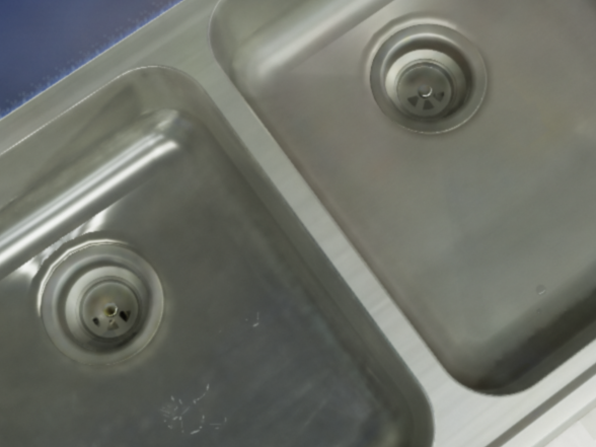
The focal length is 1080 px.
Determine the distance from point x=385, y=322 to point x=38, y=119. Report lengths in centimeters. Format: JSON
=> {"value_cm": 33.8}
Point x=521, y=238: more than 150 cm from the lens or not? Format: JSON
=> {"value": false}
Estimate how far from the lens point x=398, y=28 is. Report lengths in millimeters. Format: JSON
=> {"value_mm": 1054}
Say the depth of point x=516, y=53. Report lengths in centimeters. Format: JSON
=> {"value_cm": 104.2}
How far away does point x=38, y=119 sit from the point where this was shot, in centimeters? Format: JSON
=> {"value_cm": 90.9}
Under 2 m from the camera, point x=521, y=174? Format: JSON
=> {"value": true}
